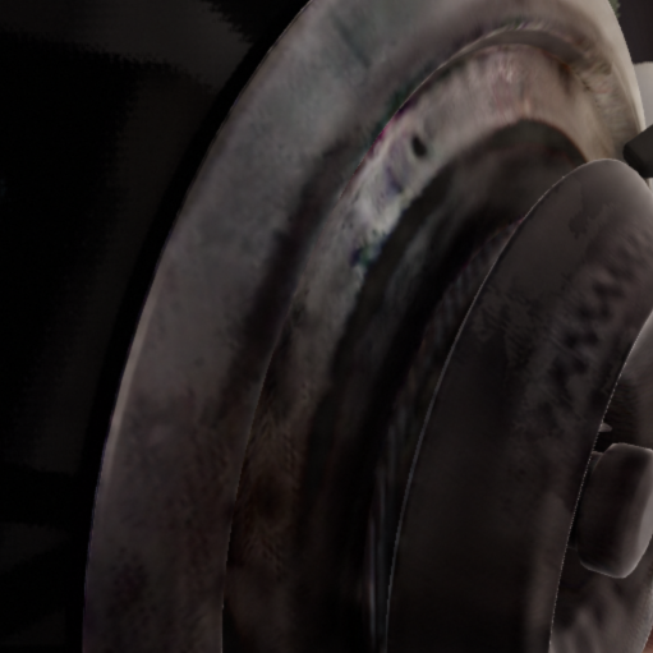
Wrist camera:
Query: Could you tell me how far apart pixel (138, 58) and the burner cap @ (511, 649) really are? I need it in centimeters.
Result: 9.1
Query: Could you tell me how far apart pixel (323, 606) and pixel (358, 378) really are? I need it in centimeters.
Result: 3.7
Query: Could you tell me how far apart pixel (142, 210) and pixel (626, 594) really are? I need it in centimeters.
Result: 14.9
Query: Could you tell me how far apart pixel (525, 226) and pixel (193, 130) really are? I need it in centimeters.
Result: 5.1
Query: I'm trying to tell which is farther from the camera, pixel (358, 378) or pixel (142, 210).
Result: pixel (358, 378)
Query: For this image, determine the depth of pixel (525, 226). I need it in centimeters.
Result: 11.6
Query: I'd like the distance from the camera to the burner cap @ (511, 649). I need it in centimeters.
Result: 10.6
